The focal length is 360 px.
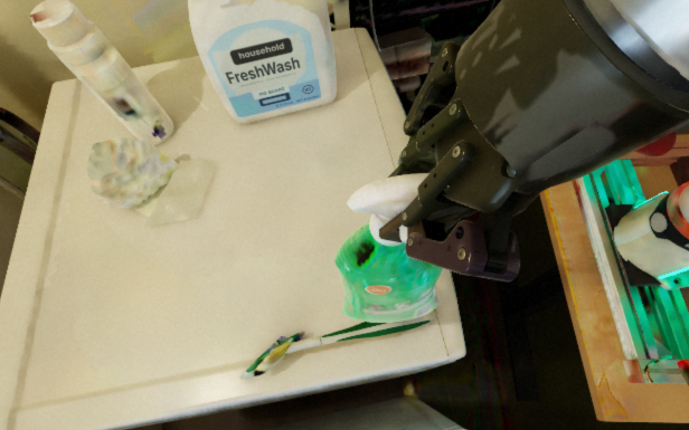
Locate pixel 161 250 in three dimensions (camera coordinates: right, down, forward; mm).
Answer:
(-297, 58, 582)

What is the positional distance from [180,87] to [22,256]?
1.347 ft

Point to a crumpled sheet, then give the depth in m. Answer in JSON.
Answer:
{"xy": [169, 196], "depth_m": 0.605}

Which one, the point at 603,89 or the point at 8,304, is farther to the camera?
the point at 8,304

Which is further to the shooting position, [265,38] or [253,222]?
[253,222]

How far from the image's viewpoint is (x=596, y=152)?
0.389 ft

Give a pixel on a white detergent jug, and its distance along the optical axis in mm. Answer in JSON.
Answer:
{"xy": [242, 43], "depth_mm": 531}

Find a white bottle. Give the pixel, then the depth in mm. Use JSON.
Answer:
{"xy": [95, 51], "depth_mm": 528}

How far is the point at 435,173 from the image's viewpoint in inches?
7.09

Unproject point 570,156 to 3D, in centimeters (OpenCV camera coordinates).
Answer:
(7.8, -2.0, 12.2)

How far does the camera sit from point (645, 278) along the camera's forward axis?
675 mm

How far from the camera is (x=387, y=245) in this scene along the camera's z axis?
0.27 metres

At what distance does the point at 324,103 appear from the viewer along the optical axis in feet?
2.23

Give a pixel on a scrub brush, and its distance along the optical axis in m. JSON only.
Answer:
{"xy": [267, 362], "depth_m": 0.452}

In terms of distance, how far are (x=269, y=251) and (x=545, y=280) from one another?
2.809 ft

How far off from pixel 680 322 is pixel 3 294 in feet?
3.85

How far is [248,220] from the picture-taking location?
59.4cm

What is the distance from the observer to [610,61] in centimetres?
9.5

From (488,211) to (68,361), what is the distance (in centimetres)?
62.3

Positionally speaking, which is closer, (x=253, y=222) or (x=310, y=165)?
(x=253, y=222)

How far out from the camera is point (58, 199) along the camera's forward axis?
64.0 cm
